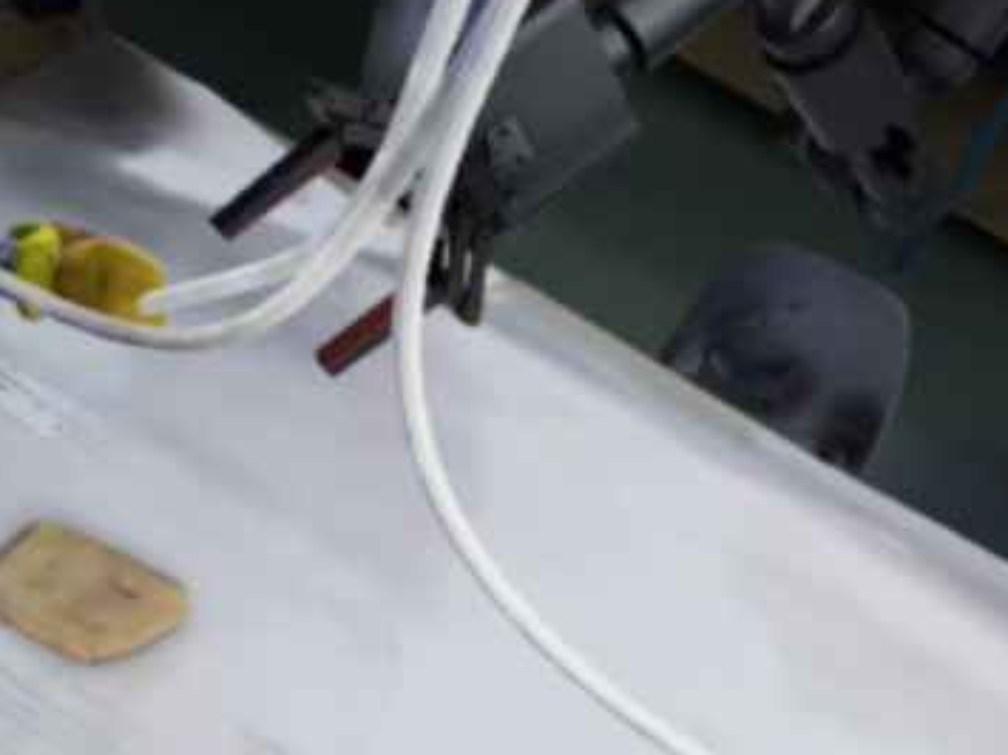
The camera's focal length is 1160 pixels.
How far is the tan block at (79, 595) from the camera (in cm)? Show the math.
Physical size: about 8.1 cm
Edge pixels: (53, 649), (105, 545)
Apparent size = sqrt((105 - 53)^2 + (649 - 545)^2) = 116 px
Depth = focal length * physical size / apparent size = 1160 * 8.1 / 116 = 81.0 cm
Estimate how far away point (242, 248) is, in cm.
109.0
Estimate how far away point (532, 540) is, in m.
0.956
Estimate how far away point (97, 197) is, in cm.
107.7
